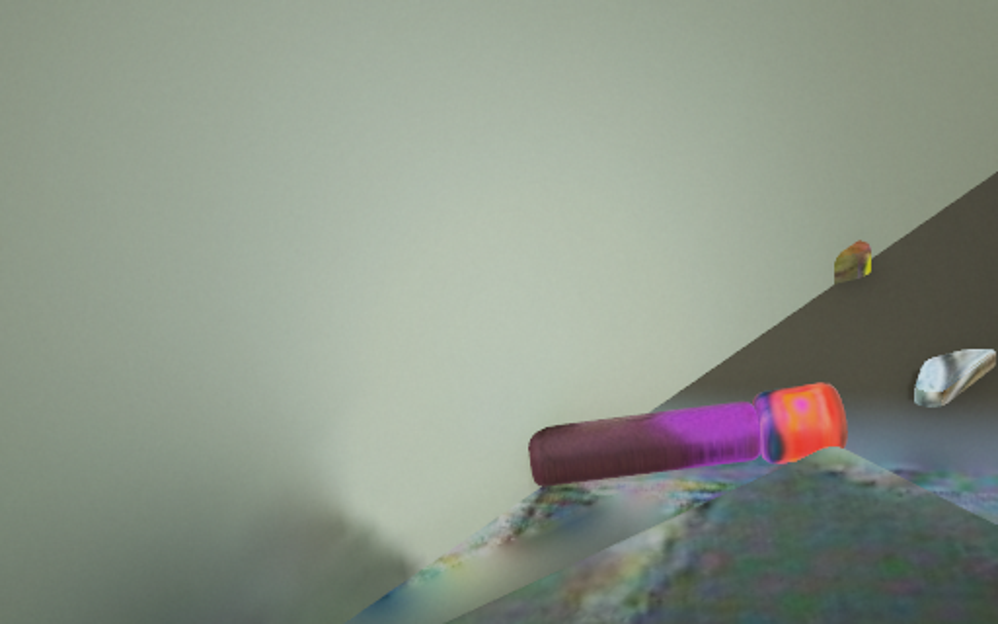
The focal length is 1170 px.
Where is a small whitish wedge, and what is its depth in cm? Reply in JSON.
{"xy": [944, 381], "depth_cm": 34.3}
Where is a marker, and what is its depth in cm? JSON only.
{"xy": [788, 429], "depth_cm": 31.8}
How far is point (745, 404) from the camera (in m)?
0.325
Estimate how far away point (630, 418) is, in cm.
32.7
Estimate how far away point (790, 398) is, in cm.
32.2
